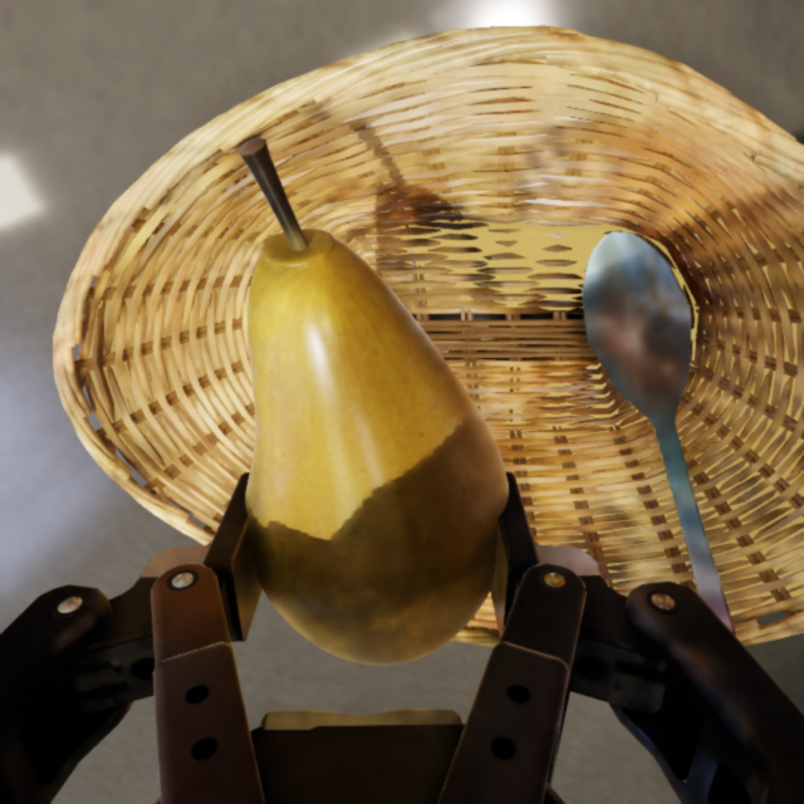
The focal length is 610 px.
Could you work out how far sideways the hand has to go to line up with the spoon at [626, 309]? (in millimetres) Just the number. Use signs: + is right.
=> 73
How deep is the spoon at [626, 309] relative to the fingertips, in the gripper's pointing direction? (in millimetres) Just the number.
=> 39
